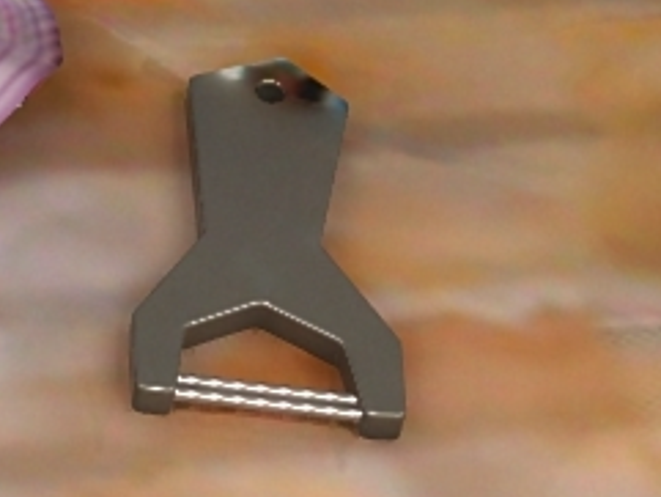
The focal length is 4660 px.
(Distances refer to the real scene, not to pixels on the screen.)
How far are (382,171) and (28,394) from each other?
0.335ft

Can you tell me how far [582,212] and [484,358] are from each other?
50mm

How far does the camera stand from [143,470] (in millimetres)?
890

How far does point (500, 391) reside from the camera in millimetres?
922

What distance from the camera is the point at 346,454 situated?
903 millimetres

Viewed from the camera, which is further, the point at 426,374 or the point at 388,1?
the point at 388,1

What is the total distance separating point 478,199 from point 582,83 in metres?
0.04

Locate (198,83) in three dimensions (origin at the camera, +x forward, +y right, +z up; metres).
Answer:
(0.957, -0.027, 0.034)

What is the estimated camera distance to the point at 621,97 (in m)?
0.99

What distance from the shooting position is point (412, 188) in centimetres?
95.8

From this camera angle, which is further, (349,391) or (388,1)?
(388,1)

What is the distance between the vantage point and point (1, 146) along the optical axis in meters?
0.95

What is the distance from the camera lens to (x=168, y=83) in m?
0.97

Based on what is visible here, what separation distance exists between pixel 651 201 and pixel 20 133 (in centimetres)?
13.2

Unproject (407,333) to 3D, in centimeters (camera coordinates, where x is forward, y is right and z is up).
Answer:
(92.9, 1.5, -1.7)

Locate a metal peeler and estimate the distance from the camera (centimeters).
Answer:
[256,223], 93.1 centimeters

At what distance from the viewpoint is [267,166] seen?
0.94 m

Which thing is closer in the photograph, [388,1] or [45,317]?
[45,317]
